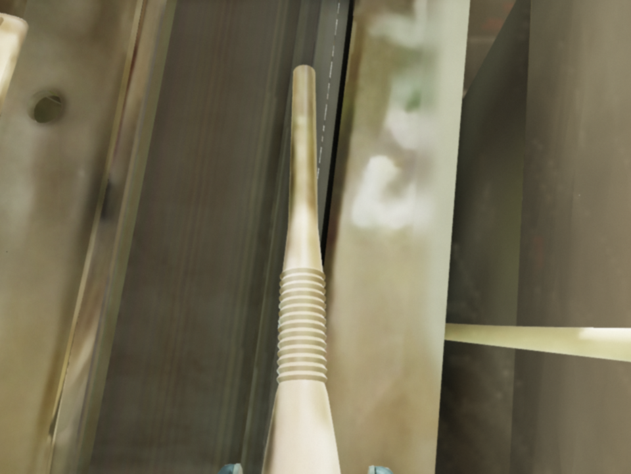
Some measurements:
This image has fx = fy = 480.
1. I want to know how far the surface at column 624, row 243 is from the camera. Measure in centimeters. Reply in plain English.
About 16.1 centimetres from the camera.
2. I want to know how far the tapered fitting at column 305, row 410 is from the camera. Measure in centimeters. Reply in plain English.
About 9.0 centimetres from the camera.
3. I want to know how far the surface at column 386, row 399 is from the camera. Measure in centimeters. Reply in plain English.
About 14.5 centimetres from the camera.
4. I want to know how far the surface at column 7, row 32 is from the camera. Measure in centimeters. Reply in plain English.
About 12.8 centimetres from the camera.
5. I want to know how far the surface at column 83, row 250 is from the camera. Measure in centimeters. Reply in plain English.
About 15.9 centimetres from the camera.
